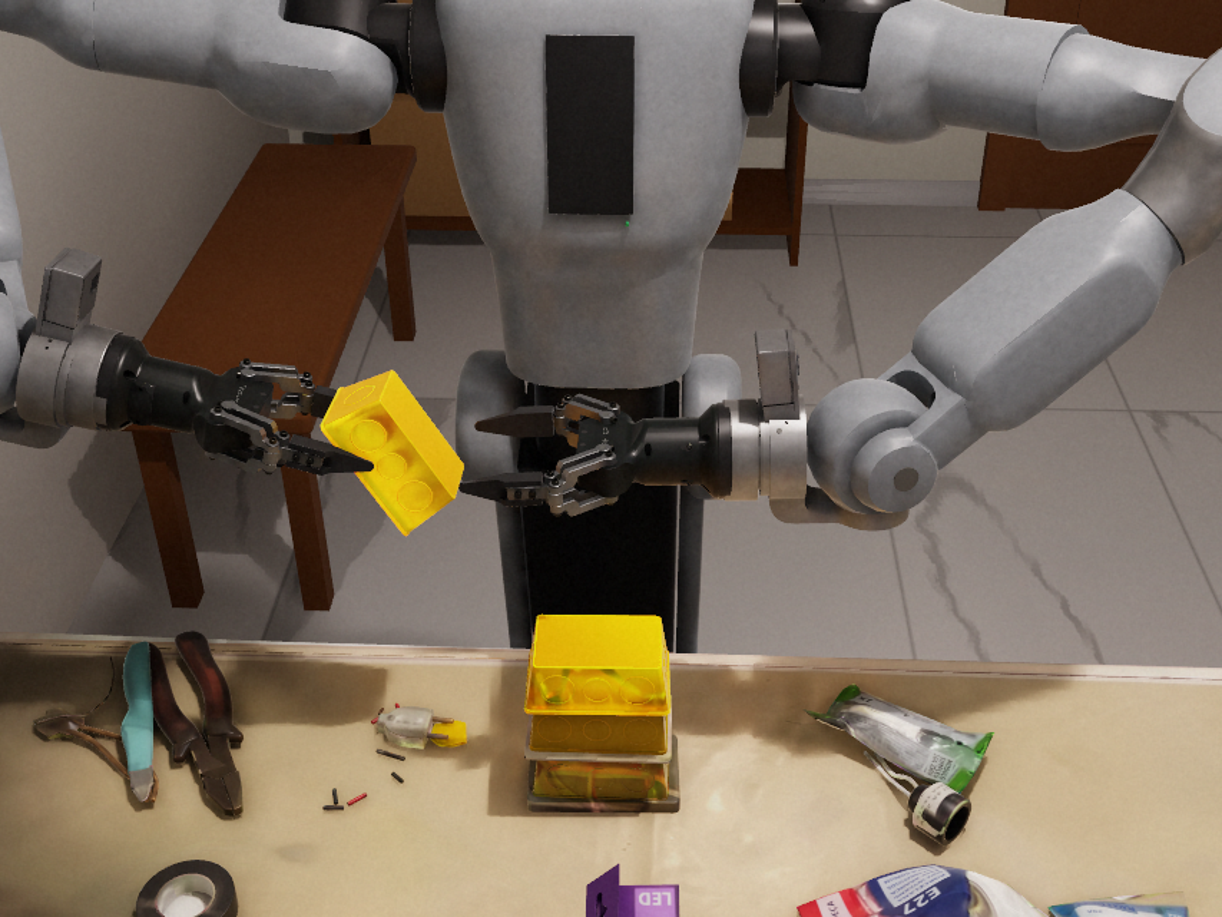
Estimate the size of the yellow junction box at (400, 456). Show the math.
True size ≈ 11.4 cm
Opposite edges: (347, 387), (441, 508)
Apparent size = √((441 − 347)² + (508 − 387)²) = 153 px
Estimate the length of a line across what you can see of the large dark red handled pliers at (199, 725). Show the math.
True size ≈ 5.3 cm
Opposite edges: (166, 736), (233, 716)
Apparent size = √((233 − 166)² + (736 − 716)²) = 70 px
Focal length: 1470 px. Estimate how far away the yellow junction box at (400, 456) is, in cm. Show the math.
Distance from the camera = focal length × true size / apparent size = 1470 × 11.4 / 153 = 109.5 cm
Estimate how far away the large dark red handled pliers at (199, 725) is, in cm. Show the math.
Distance from the camera = focal length × true size / apparent size = 1470 × 5.3 / 70 = 111.3 cm
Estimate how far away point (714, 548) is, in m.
2.747
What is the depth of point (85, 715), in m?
1.185
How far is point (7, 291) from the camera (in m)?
1.065
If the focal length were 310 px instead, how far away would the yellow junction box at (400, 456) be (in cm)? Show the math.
Distance from the camera = focal length × true size / apparent size = 310 × 11.4 / 153 = 23.1 cm
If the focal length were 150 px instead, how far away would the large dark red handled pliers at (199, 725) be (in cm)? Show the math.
Distance from the camera = focal length × true size / apparent size = 150 × 5.3 / 70 = 11.4 cm
